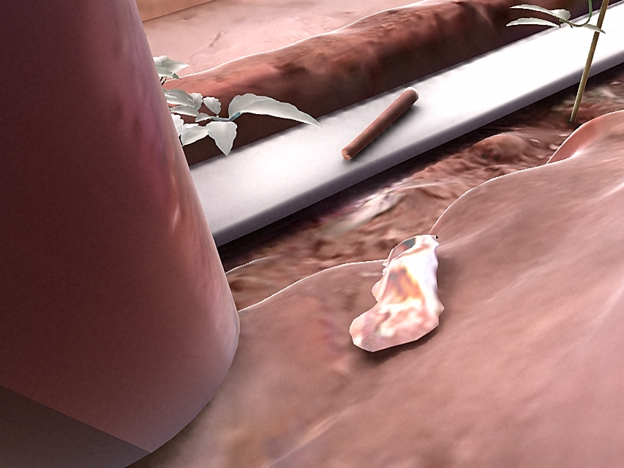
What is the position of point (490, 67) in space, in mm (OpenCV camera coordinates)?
(150, -140, 468)

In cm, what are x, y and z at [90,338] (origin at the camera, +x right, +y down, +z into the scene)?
(-3.1, 1.5, 7.7)

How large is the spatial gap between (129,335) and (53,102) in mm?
46

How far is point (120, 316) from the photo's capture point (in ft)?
0.27

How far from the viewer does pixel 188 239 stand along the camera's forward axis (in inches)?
3.88

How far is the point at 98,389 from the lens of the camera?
0.293 ft

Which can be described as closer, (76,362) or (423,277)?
(76,362)

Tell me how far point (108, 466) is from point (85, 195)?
0.296ft

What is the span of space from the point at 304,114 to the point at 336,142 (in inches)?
6.35

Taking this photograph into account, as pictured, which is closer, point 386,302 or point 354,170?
point 386,302

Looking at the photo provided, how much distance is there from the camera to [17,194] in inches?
2.02

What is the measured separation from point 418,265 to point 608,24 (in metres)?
0.48

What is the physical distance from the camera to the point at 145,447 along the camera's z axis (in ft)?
0.42

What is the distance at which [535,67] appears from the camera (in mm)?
462

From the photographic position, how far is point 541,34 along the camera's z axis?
20.35 inches

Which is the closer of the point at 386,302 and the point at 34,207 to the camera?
the point at 34,207

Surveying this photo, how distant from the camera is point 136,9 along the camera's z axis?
7.1 cm
